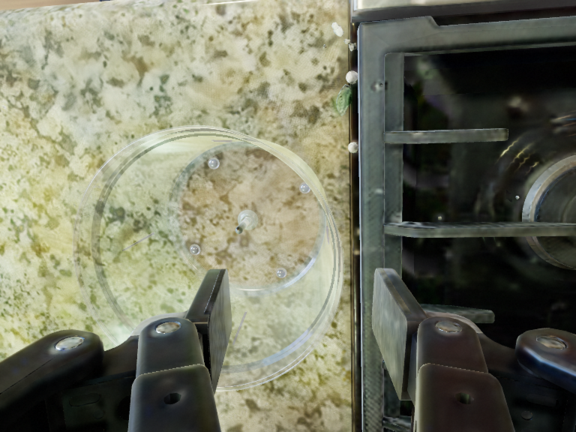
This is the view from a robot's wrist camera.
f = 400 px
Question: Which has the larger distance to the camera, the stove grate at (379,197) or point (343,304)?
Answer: point (343,304)

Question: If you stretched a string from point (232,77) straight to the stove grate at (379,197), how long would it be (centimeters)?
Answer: 12.9

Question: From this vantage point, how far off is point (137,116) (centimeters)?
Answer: 29.1

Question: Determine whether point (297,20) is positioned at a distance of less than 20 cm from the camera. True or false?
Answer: false

